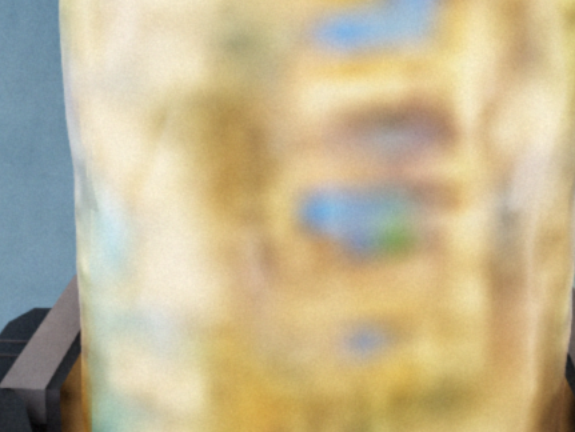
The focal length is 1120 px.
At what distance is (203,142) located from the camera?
107 mm

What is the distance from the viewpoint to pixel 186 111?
107mm

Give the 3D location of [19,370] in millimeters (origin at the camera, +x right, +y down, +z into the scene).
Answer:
(-29, 17, 124)

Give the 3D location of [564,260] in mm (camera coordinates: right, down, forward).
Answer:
(28, 5, 114)

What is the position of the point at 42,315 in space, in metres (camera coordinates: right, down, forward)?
(-0.032, 0.013, 0.149)

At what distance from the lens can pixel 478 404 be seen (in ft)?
0.380

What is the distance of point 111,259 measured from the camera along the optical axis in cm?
11.3

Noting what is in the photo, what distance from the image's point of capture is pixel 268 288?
11.2cm

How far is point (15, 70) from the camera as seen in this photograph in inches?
8.59

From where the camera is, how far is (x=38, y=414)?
12.1 centimetres

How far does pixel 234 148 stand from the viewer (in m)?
0.107

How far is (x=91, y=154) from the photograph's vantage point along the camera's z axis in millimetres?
110
